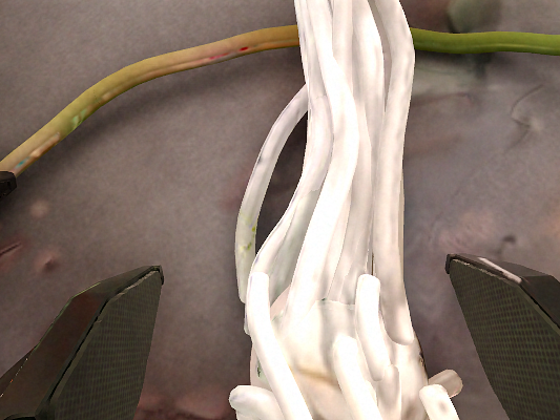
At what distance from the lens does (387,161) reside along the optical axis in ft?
0.33

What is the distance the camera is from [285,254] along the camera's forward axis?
0.10 metres

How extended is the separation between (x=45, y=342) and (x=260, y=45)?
4.43 inches

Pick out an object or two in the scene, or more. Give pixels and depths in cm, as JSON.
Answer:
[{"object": "yellow-green stem", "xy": [100, 97], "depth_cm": 14.1}]

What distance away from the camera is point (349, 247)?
3.81 inches

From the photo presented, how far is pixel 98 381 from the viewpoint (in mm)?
69

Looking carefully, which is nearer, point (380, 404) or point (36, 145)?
point (380, 404)

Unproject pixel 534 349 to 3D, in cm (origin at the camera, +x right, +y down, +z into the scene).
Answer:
(4.5, 2.5, 7.0)

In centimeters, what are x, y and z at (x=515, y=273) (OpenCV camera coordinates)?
(4.8, 1.3, 7.9)

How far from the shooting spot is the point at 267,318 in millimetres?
95

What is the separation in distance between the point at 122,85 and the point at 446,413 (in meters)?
0.14

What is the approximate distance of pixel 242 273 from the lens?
0.12m

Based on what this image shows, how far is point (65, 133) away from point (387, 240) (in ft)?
0.39

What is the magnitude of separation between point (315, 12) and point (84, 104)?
8.6 cm

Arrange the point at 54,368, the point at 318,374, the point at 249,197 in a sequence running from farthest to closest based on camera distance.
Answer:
the point at 249,197
the point at 318,374
the point at 54,368

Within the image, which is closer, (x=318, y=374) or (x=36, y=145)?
(x=318, y=374)

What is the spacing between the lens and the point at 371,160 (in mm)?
103

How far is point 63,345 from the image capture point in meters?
0.07
